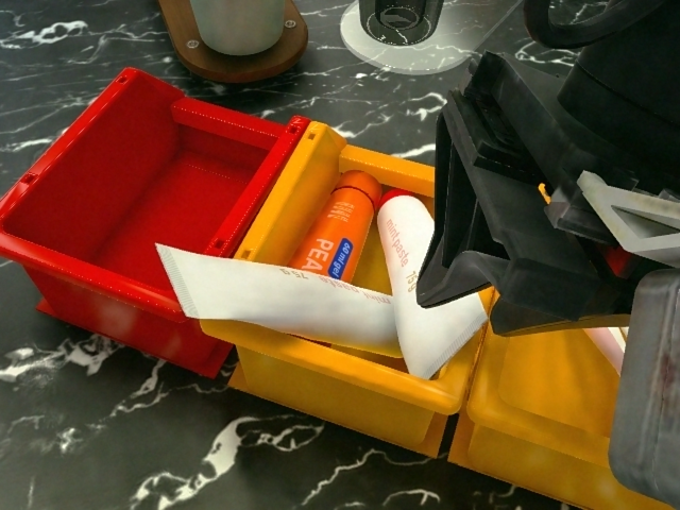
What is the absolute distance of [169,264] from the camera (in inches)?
10.65

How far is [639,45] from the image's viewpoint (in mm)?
155

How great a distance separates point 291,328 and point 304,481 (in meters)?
0.093

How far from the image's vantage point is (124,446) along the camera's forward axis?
1.112ft

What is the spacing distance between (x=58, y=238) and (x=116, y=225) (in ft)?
0.173

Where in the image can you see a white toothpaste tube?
(230,293)

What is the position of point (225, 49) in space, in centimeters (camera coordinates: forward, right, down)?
(47.8, -8.2, -14.8)

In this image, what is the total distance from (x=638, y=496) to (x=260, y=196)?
0.735 feet

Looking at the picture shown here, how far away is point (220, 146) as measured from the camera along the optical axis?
1.478ft

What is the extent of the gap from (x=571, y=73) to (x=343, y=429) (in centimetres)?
22.7

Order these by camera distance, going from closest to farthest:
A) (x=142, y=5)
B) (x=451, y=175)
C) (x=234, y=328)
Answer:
1. (x=451, y=175)
2. (x=234, y=328)
3. (x=142, y=5)

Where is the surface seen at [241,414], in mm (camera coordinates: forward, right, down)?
(350, -52, 84)

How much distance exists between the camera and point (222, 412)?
0.351 metres

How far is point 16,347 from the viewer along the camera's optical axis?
0.372 meters

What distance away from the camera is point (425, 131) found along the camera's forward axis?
1.584 ft

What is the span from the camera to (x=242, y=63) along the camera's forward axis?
0.480 m

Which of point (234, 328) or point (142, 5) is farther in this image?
point (142, 5)

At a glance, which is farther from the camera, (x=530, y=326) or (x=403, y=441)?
(x=403, y=441)
